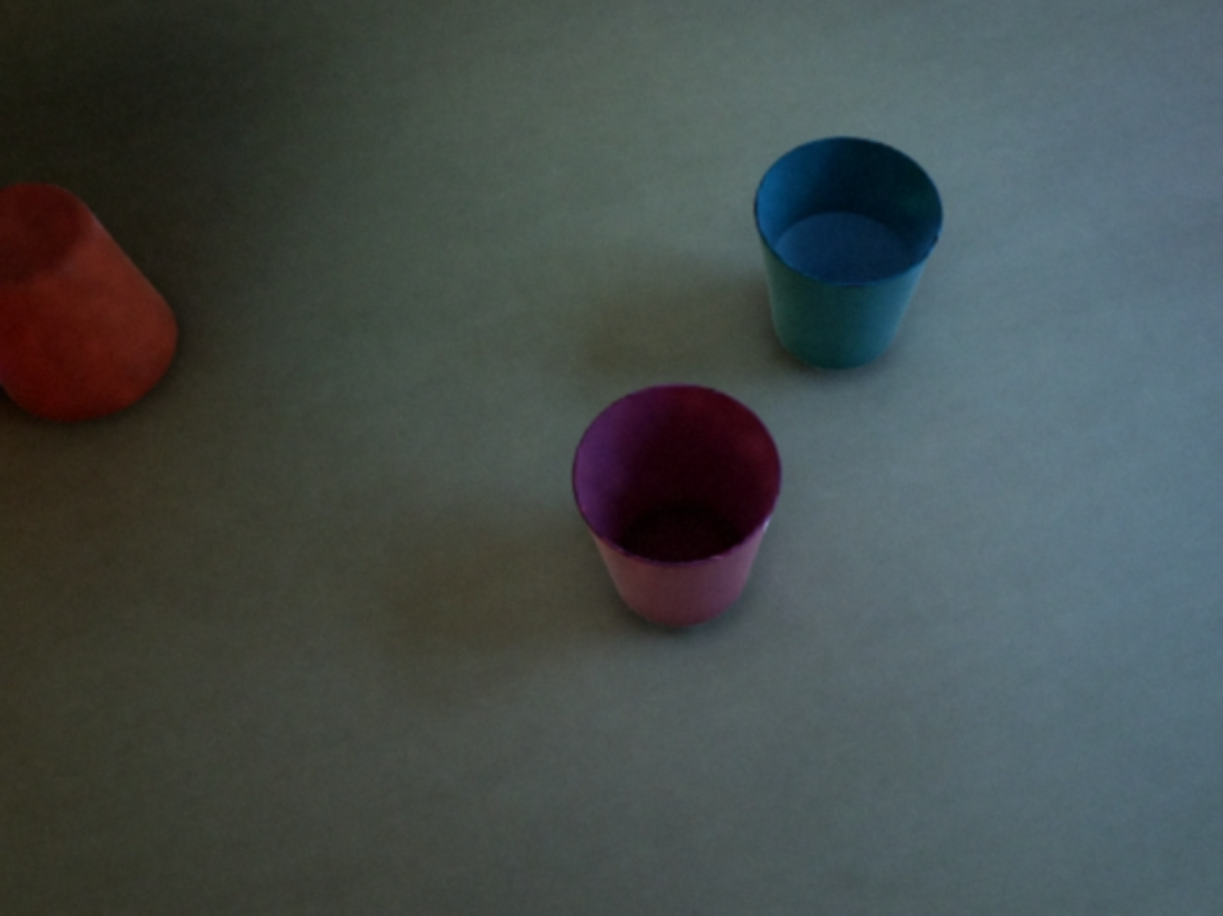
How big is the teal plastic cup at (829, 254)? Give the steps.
Actual span ≈ 9.7 cm
Edge pixels: (787, 350), (879, 142)
Apparent span = sqrt((879 - 787)^2 + (350 - 142)^2) = 227 px
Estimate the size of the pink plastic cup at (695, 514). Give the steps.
Actual span ≈ 9.3 cm
Edge pixels: (636, 390), (736, 600)
Apparent span = sqrt((736 - 636)^2 + (600 - 390)^2) = 233 px
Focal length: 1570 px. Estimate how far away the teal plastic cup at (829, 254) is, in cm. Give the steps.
Depth = focal length * actual span / apparent span = 1570 * 9.7 / 227 = 67.1 cm
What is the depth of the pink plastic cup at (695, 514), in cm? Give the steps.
Depth = focal length * actual span / apparent span = 1570 * 9.3 / 233 = 62.7 cm
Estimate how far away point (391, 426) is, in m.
0.669
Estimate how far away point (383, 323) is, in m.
0.695
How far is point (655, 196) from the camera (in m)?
0.734
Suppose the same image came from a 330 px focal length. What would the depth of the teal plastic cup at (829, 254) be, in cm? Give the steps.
Depth = focal length * actual span / apparent span = 330 * 9.7 / 227 = 14.1 cm
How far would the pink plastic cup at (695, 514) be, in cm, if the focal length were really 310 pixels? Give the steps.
Depth = focal length * actual span / apparent span = 310 * 9.3 / 233 = 12.4 cm
